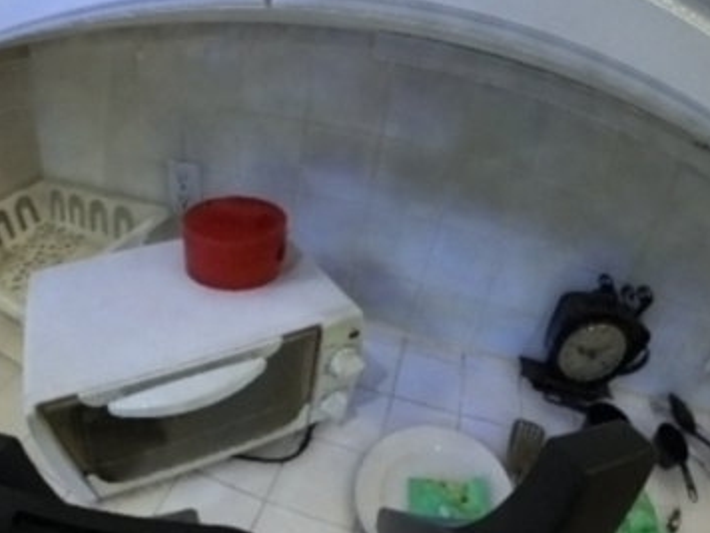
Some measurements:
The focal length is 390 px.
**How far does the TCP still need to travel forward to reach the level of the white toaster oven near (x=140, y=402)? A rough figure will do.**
15 cm

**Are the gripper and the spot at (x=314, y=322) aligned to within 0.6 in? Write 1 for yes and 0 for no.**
0

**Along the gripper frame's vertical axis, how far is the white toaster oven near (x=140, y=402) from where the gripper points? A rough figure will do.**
4 cm down

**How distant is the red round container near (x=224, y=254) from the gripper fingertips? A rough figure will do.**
28 cm

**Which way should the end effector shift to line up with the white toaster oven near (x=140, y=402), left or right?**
left

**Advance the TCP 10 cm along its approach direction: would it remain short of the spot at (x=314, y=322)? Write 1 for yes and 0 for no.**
1

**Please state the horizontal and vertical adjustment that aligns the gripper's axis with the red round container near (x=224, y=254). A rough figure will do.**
6 cm left, 5 cm up

